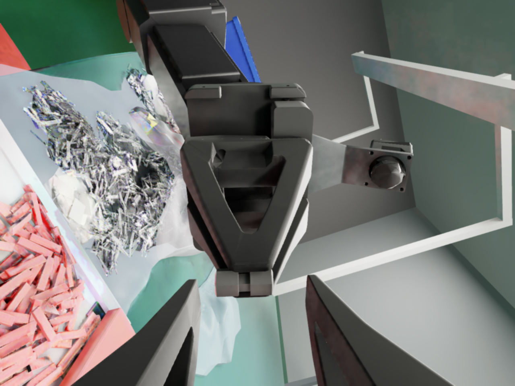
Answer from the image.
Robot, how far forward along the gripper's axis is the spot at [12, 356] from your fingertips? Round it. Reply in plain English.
Around 6 centimetres to go.

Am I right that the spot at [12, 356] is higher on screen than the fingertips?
No.

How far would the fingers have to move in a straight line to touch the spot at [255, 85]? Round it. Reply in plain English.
11 centimetres in a straight line.

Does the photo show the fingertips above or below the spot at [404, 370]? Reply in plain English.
In the photo, the fingertips are above the spot at [404, 370].

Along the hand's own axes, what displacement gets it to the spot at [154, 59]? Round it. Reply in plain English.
10 centimetres to the left, 5 centimetres up and 30 centimetres forward to get there.

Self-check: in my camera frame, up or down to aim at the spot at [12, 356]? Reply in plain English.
It has to go down to point at the spot at [12, 356].

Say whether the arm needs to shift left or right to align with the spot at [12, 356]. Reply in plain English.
left

